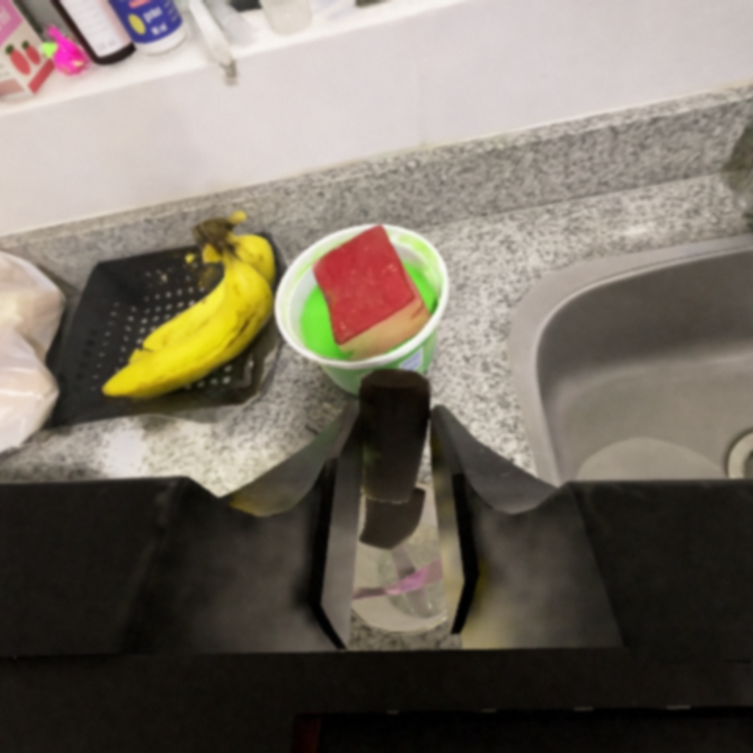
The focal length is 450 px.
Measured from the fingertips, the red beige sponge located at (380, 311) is 0.210 m away.
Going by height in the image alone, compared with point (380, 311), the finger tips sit lower.
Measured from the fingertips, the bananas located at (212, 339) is 0.330 m away.
